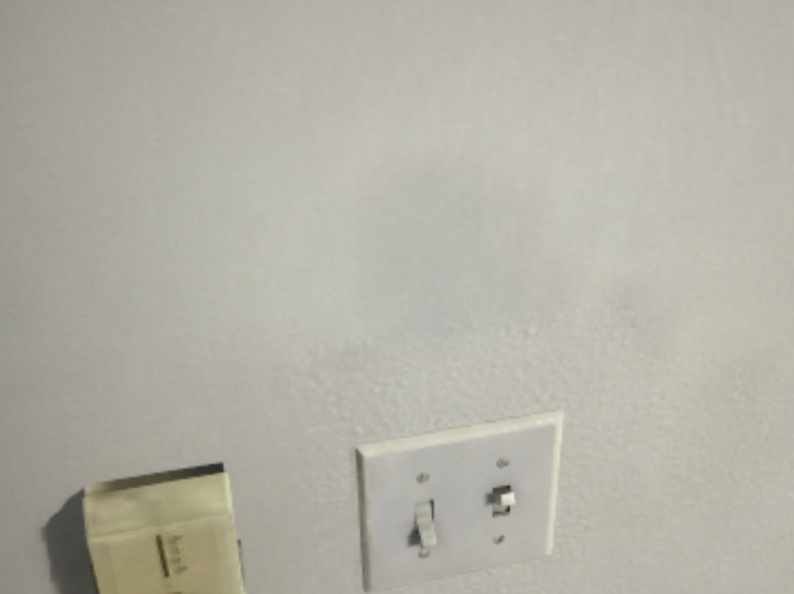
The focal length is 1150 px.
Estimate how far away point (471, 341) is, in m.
0.585
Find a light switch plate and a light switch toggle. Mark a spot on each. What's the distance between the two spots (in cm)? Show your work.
Light switch plate: pixel (474, 467), depth ~ 63.1 cm
Light switch toggle: pixel (421, 508), depth ~ 64.0 cm
Offset across the image ~ 3.7 cm
Depth offset = 64.0 - 63.1 = 0.9 cm
Straight-line distance = sqrt(offset across the image**2 + depth offset**2) = sqrt(3.7**2 + 0.9**2) = 3.8 cm
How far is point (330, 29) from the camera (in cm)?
47.0
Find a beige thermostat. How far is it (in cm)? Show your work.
Position in the image: (189, 556)
Edges: (95, 587), (242, 560)
Span in pixels = sqrt((242 - 95)**2 + (587 - 560)**2) = 149 px
Physical span ~ 7.2 cm
Distance = focal length * physical span / span in pixels = 1150 * 7.2 / 149 = 55.6 cm
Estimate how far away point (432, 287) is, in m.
0.559
